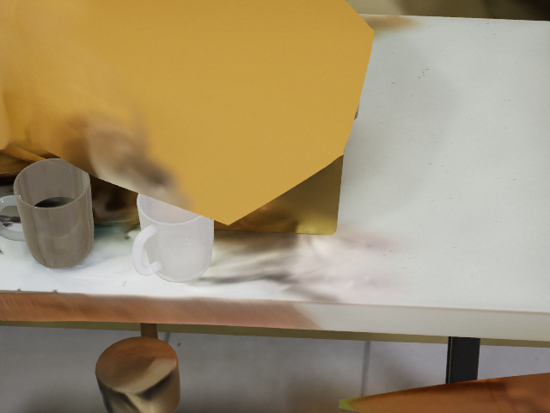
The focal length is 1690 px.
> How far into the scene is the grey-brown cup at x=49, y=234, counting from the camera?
1.64 m
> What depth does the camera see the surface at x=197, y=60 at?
1.62 m
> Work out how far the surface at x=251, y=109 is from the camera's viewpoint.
1.61 m
